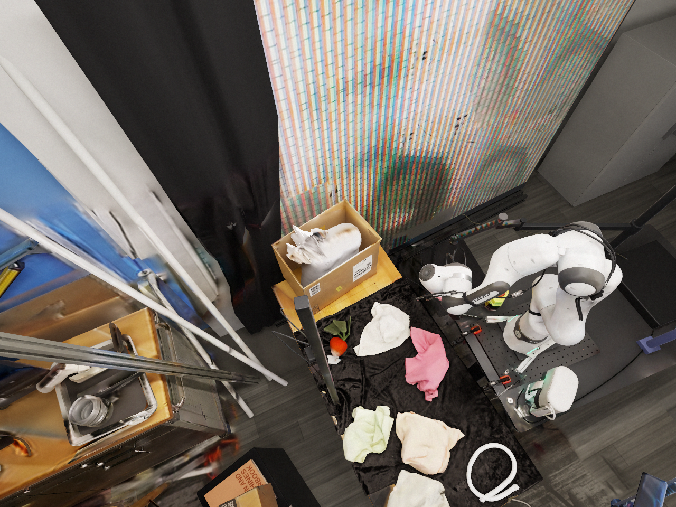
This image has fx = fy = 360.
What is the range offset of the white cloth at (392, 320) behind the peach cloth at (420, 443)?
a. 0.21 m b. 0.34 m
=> a
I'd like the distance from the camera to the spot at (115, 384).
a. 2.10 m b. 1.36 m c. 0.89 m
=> b
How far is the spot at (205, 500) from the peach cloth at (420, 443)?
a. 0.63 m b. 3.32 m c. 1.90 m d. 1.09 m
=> d
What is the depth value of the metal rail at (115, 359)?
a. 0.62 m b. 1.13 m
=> b
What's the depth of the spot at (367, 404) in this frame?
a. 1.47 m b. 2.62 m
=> a
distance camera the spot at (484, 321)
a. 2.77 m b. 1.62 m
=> b
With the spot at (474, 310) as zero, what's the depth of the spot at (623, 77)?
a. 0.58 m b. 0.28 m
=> a
